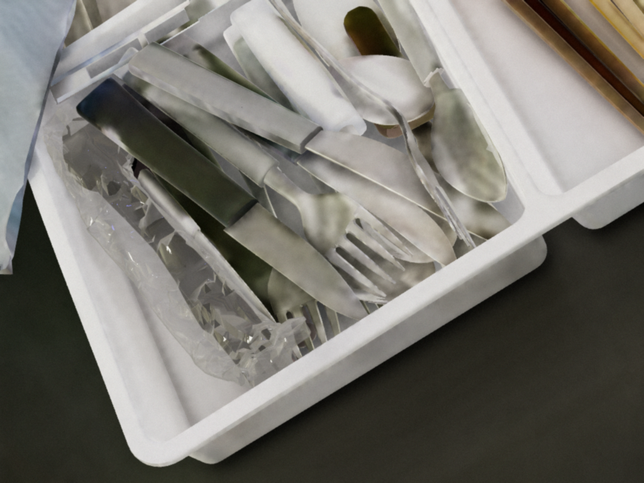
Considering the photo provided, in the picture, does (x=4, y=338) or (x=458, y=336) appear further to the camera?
(x=4, y=338)

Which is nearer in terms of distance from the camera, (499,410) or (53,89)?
(499,410)

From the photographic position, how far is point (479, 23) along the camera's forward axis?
2.922 feet

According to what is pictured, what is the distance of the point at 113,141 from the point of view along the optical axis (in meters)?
0.913

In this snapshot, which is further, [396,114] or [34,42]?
[34,42]

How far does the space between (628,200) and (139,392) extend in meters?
0.213

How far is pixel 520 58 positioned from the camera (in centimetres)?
87.3

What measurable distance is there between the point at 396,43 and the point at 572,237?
13.4 centimetres

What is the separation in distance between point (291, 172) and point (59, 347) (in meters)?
0.131

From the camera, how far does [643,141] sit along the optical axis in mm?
828

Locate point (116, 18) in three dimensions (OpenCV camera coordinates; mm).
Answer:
(-94, -101, 929)

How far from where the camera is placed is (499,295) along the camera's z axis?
2.718 feet

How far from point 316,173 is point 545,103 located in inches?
3.97

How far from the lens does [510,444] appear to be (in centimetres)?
79.6

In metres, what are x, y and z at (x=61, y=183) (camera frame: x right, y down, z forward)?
(-0.117, -0.026, 0.914)

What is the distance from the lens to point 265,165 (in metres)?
0.867

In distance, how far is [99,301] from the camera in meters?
0.864
